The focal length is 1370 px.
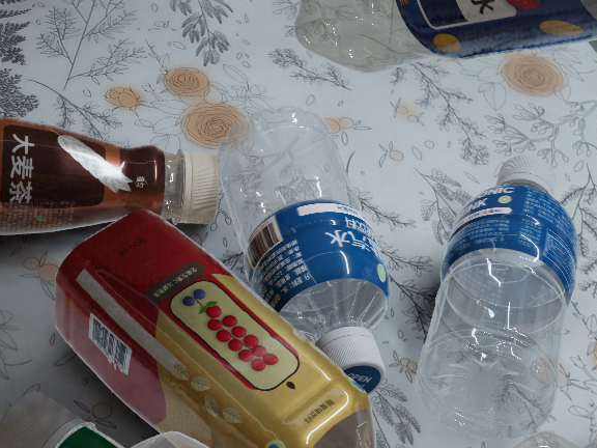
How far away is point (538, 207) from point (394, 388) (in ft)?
0.36

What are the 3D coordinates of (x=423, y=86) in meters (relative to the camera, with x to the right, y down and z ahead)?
(0.074, -0.082, 0.814)

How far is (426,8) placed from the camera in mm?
460

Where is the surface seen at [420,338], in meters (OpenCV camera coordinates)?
(0.060, 0.056, 0.674)

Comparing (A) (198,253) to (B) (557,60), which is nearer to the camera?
(A) (198,253)

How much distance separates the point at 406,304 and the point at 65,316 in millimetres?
176

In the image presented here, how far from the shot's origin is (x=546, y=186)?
27.40 inches

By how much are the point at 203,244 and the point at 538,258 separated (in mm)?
174

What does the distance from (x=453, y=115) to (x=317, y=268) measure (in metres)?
0.21

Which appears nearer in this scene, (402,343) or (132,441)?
(132,441)

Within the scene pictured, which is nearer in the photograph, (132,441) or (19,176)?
(132,441)

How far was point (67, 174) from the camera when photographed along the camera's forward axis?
66.5cm

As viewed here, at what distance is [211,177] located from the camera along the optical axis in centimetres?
68.9

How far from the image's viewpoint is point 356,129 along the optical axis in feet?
2.56

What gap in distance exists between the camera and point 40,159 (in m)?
0.66

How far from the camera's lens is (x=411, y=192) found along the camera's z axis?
748mm

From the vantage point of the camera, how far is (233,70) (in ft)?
2.65

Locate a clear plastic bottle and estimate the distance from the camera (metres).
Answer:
(481,346), 0.591 metres
